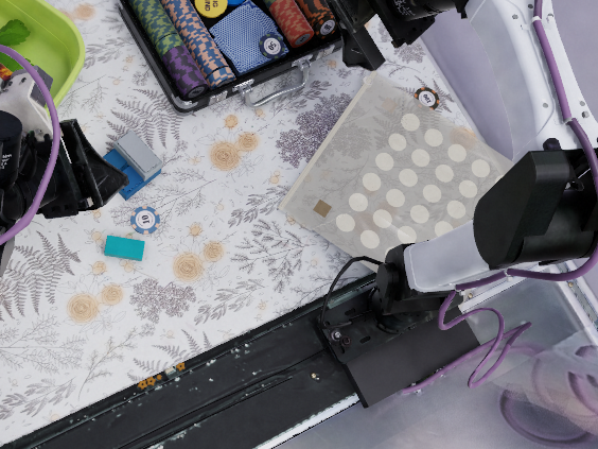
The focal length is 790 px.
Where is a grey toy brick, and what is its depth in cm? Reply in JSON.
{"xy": [143, 158], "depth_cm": 106.0}
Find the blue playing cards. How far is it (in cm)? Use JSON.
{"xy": [227, 33], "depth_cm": 117.0}
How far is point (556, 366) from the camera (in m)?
1.085
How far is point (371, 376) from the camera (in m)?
1.023
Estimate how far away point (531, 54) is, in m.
0.678
